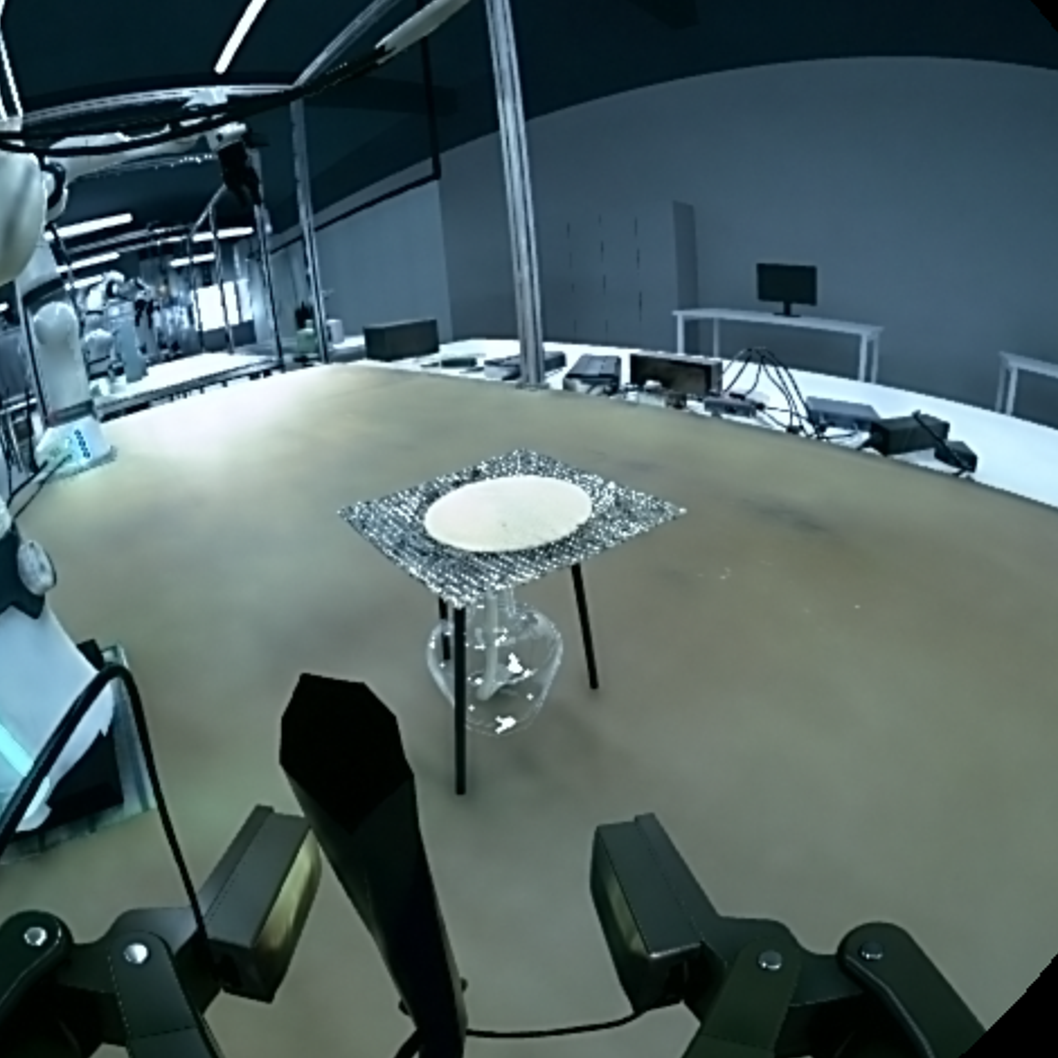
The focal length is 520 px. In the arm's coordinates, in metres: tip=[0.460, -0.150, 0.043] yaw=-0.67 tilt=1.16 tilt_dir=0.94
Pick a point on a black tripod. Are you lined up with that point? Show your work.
Black tripod: pixel (458, 671)
Going straight down, the gripper lands at: (483, 947)
Gap right in the image ≈ -0.004 m
Gap up in the image ≈ 0.102 m
Image right, in the arm's axes = (cos(yaw), sin(yaw)) = (cos(-0.67), sin(-0.67)) = (0.784, -0.621)
Image up, in the arm's axes = (-sin(yaw), cos(yaw)) = (0.621, 0.784)
Move = gap right × image right + gap up × image up = -0.004 × (0.784, -0.621) + 0.102 × (0.621, 0.784) = (0.060, 0.082) m
Target = tip + move = (0.460, -0.150) + (0.060, 0.082) = (0.520, -0.068) m
Distance to move = √(0.060² + 0.082²) = 0.102 m
Lined up (within 0.02 m)? 0.102 ≥ 0.02, so no
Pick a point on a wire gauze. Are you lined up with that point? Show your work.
Wire gauze: pixel (509, 521)
Going straight down, the gripper lands at: (483, 947)
Gap right in the image ≈ 0.025 m
Gap up in the image ≈ 0.140 m
Image right, in the arm's axes = (cos(yaw), sin(yaw)) = (cos(-0.67), sin(-0.67)) = (0.784, -0.621)
Image up, in the arm's axes = (-sin(yaw), cos(yaw)) = (0.621, 0.784)
Move = gap right × image right + gap up × image up = 0.025 × (0.784, -0.621) + 0.140 × (0.621, 0.784) = (0.107, 0.094) m
Target = tip + move = (0.460, -0.150) + (0.107, 0.094) = (0.567, -0.056) m
Distance to move = √(0.107² + 0.094²) = 0.142 m
Lined up (within 0.02 m)? 0.142 ≥ 0.02, so no
